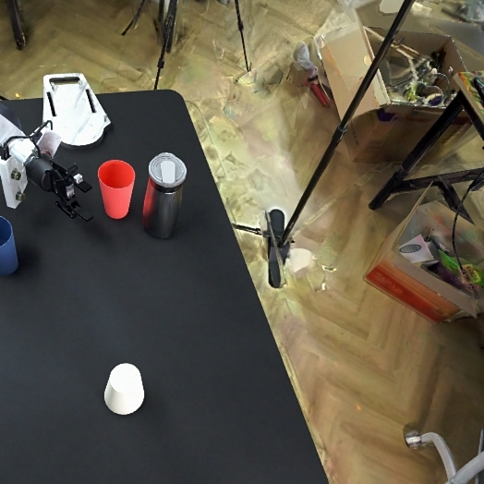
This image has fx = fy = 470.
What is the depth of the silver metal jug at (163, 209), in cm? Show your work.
Real span ≈ 9.1 cm
Endpoints: (144, 206), (180, 212)
Span in the image = √((180 - 144)² + (212 - 206)²) = 36 px
Depth = focal length · real span / span in the image = 470 · 9.1 / 36 = 118.8 cm
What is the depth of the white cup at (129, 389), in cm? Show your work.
Real span ≈ 7.9 cm
Endpoints: (105, 389), (143, 389)
Span in the image = 143 - 105 = 38 px
Depth = focal length · real span / span in the image = 470 · 7.9 / 38 = 97.7 cm
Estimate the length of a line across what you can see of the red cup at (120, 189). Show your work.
Real span ≈ 7.5 cm
Endpoints: (100, 189), (132, 189)
Span in the image = 132 - 100 = 32 px
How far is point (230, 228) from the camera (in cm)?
132.4
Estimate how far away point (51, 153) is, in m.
1.112
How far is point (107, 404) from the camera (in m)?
1.041
